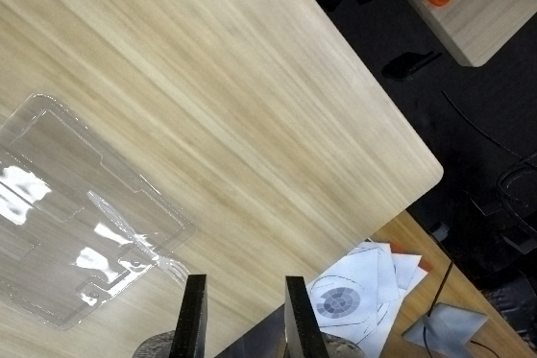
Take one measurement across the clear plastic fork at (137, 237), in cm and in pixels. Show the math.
Physical size ≈ 16.2 cm
Opposite edges: (85, 193), (181, 275)
Size in the image = √((181 − 85)² + (275 − 193)²) = 126 px
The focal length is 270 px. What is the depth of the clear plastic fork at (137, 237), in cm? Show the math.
Distance from the camera = focal length × physical size / size in the image = 270 × 16.2 / 126 = 34.7 cm
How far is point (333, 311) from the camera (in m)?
0.674
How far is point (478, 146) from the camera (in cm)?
139.6
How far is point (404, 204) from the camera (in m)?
0.363
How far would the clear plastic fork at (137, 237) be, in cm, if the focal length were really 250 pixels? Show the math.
Distance from the camera = focal length × physical size / size in the image = 250 × 16.2 / 126 = 32.1 cm
